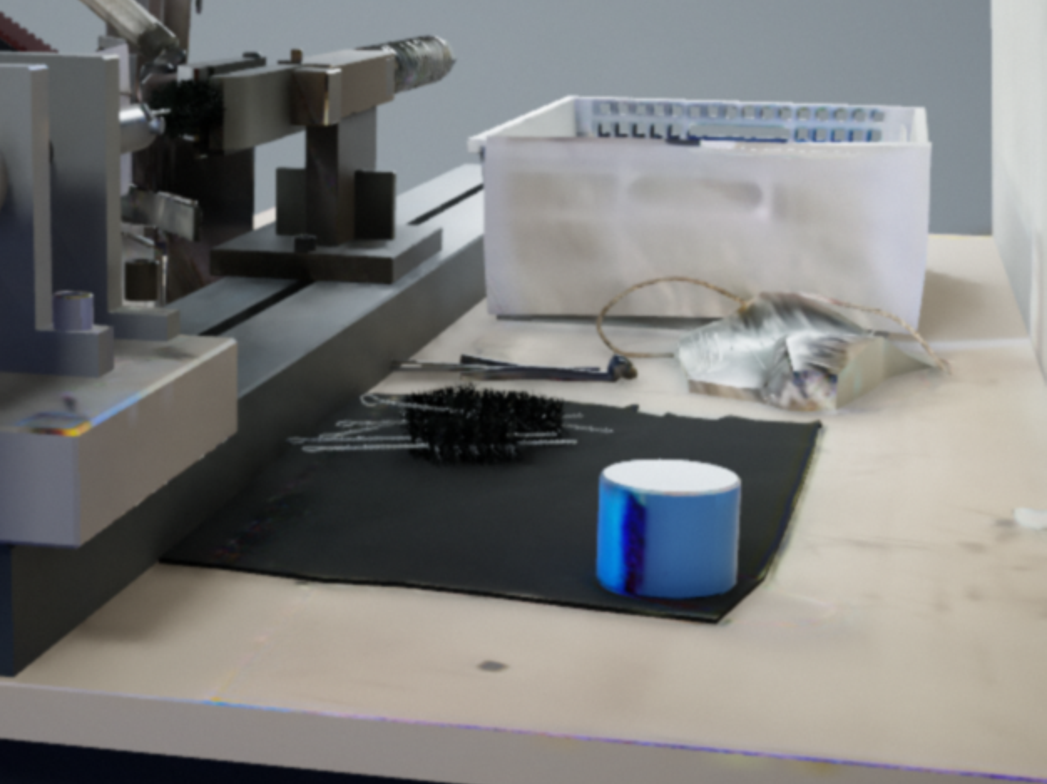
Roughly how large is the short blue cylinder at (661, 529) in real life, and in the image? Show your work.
Physical size ≈ 4.8 cm
Edge pixels: (598, 527), (738, 532)
Size in the image = √((738 − 598)² + (532 − 527)²) = 140 px
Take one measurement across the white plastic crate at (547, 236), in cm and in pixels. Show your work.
Physical size ≈ 25.3 cm
Edge pixels: (483, 209), (927, 216)
Size in the image = √((927 − 483)² + (216 − 209)²) = 444 px
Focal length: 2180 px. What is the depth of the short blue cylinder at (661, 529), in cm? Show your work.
Depth = focal length × physical size / size in the image = 2180 × 4.8 / 140 = 74.7 cm
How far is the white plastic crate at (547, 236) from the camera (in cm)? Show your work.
Depth = focal length × physical size / size in the image = 2180 × 25.3 / 444 = 124.2 cm
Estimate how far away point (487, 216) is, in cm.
127.7
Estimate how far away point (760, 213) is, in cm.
124.7
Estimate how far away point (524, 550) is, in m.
0.81
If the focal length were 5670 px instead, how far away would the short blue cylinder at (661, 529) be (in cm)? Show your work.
Depth = focal length × physical size / size in the image = 5670 × 4.8 / 140 = 194.4 cm
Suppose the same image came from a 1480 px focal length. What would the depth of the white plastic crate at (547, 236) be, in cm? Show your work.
Depth = focal length × physical size / size in the image = 1480 × 25.3 / 444 = 84.3 cm
